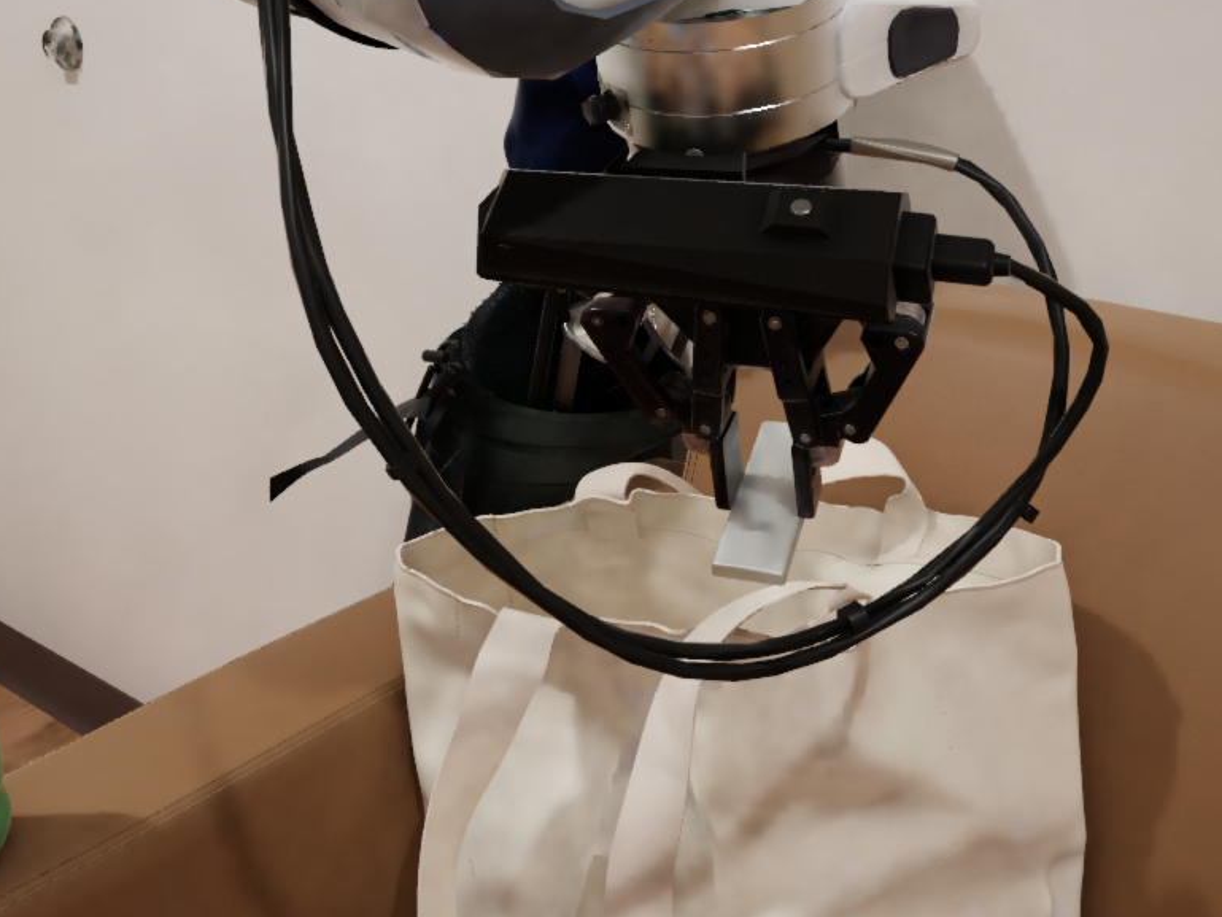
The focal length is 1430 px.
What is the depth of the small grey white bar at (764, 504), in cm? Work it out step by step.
True span ≈ 2.9 cm
Edges: (735, 494), (797, 515)
Apparent span = √((797 - 735)² + (515 - 494)²) = 65 px
Distance from the camera = focal length × true span / apparent span = 1430 × 2.9 / 65 = 63.8 cm
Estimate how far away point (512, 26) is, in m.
0.37
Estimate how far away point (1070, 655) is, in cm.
70.0
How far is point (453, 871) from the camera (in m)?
0.72
